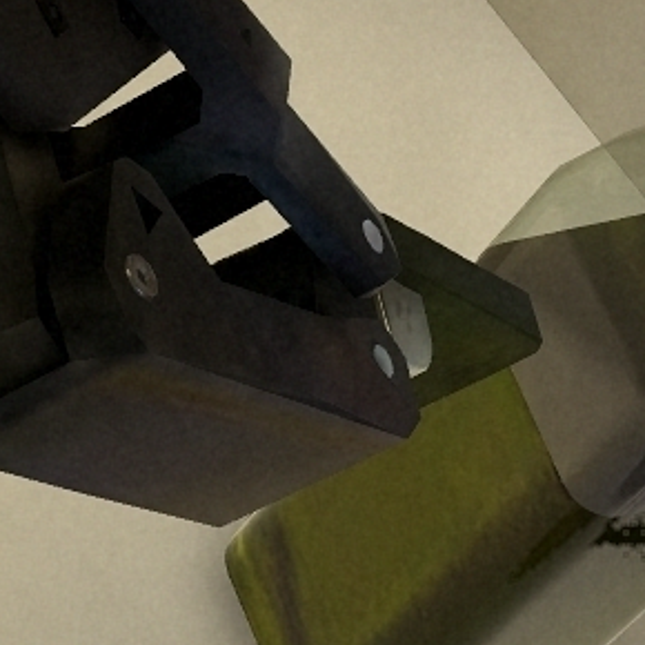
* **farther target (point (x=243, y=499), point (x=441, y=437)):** Point (x=441, y=437).
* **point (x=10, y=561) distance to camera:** 33.4 in.
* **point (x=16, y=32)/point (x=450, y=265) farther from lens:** Point (x=450, y=265).
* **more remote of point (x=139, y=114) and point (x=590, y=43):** Point (x=590, y=43).
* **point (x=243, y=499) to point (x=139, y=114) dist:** 1.7 in.
